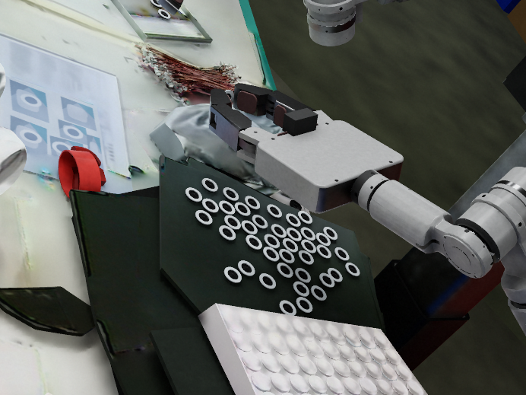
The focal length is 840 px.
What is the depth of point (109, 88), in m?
1.41
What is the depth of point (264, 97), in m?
1.20
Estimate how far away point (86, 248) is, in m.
1.07
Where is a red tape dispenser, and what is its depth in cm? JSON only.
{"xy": [87, 174], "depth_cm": 115.1}
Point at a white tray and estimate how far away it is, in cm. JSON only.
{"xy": [279, 361], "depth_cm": 100.2}
